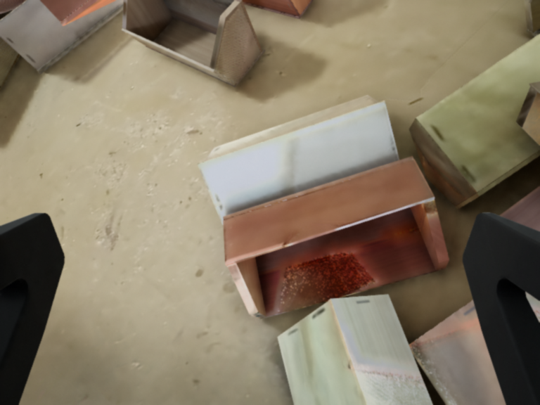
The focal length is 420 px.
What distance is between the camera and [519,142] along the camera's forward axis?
23.3 cm

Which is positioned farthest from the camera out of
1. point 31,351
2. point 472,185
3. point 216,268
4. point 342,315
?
point 216,268

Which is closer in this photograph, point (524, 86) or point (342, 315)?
point (342, 315)

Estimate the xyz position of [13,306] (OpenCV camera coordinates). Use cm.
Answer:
(-5.1, 2.0, 8.3)

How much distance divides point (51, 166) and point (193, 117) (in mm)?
142

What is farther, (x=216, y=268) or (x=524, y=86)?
(x=216, y=268)

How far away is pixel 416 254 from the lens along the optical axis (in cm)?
26.3

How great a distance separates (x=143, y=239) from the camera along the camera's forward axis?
1.074 feet

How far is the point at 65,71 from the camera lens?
0.44m

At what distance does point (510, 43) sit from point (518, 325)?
0.979ft

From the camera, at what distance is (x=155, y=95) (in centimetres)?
38.9

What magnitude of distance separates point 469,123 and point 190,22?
285 mm

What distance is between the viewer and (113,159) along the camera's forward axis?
1.216 ft

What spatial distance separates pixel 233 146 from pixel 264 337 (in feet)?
0.43

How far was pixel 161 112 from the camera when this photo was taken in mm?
378

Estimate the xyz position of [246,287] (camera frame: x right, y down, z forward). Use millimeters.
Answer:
(-14, 51, 251)

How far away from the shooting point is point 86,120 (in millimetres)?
401
